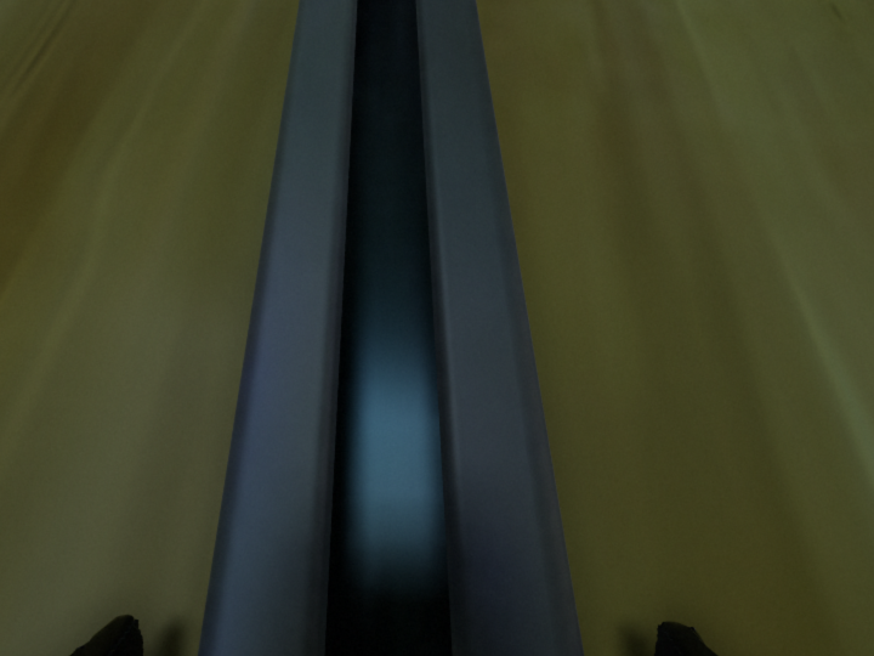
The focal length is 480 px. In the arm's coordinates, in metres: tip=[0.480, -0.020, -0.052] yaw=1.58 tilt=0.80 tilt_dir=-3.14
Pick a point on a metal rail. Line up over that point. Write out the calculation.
Metal rail: at (390, 492)
Spot straight below the gripper: (395, 632)
Error right in the picture ≈ -0.001 m
Error up in the picture ≈ 0.026 m
Picture right, in the arm's axes = (cos(yaw), sin(yaw)) = (cos(1.58), sin(1.58)) = (-0.009, 1.000)
Picture up, in the arm's axes = (-sin(yaw), cos(yaw)) = (-1.000, -0.009)
Move = error right × picture right + error up × picture up = -0.001 × (-0.009, 1.000) + 0.026 × (-1.000, -0.009) = (-0.026, -0.001) m
Goal = tip + move = (0.480, -0.020) + (-0.026, -0.001) = (0.454, -0.021) m
Length of the move = √((-0.026)² + (-0.001)²) = 0.026 m
Lined up before moving (within 0.02 m)? 0.026 ≥ 0.02, so no
